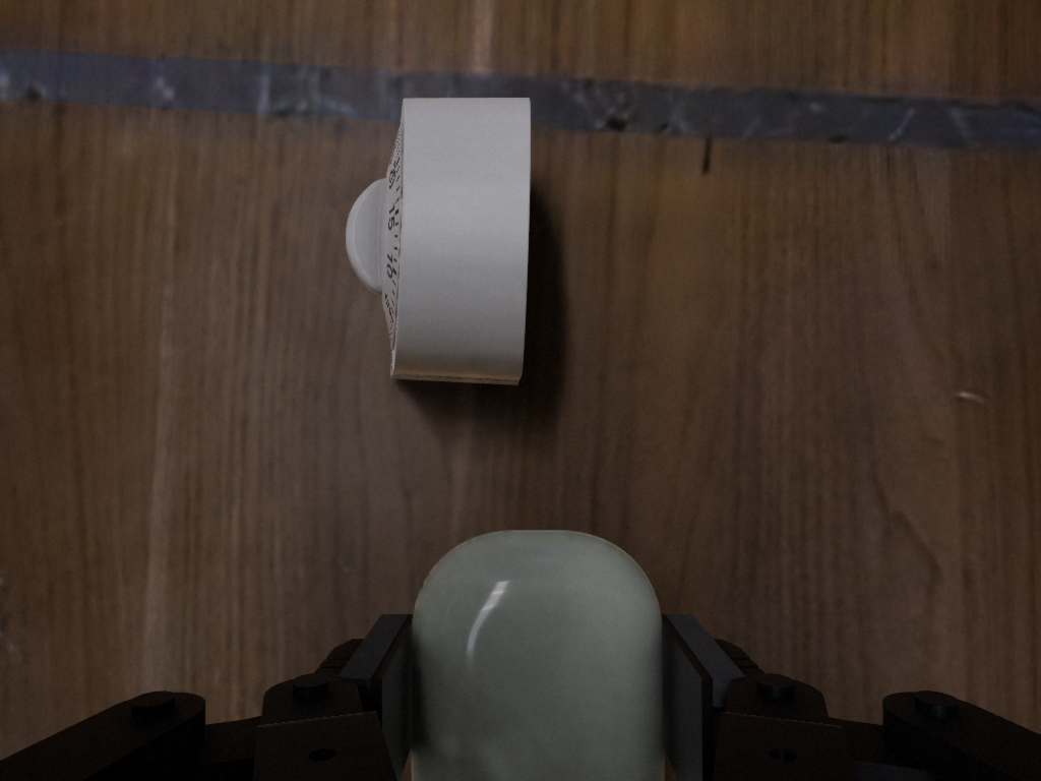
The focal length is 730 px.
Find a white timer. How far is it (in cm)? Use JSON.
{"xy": [468, 323], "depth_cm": 18.6}
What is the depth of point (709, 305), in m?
0.263
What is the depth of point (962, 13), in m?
0.269
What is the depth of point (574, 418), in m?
0.260
